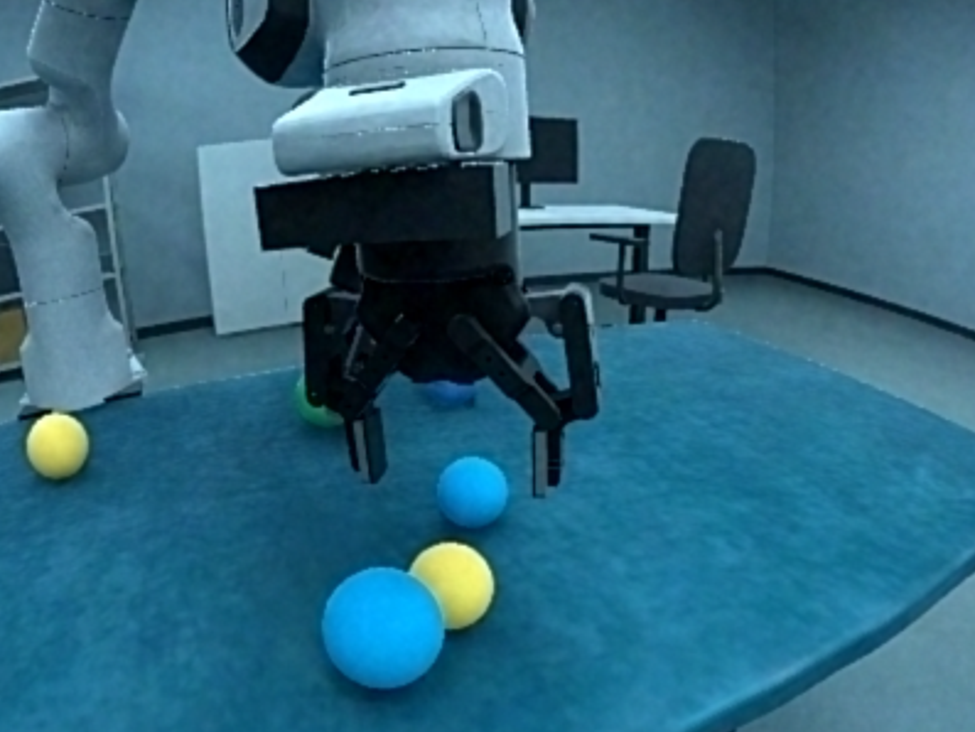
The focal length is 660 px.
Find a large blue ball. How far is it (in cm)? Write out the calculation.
Location: (399, 625)
Endpoints: (322, 627), (444, 627)
Apparent size = 444 - 322 = 122 px
Actual size ≈ 6.1 cm
Depth = focal length · actual size / apparent size = 660 · 6.1 / 122 = 33.0 cm
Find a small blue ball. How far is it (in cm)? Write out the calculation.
Location: (477, 490)
Endpoints: (447, 516), (497, 466)
Apparent size = √((497 - 447)² + (516 - 466)²) = 71 px
Actual size ≈ 5.0 cm
Depth = focal length · actual size / apparent size = 660 · 5.0 / 71 = 46.5 cm
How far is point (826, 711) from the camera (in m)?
1.120
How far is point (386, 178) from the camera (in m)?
0.207
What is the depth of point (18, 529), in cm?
48.4
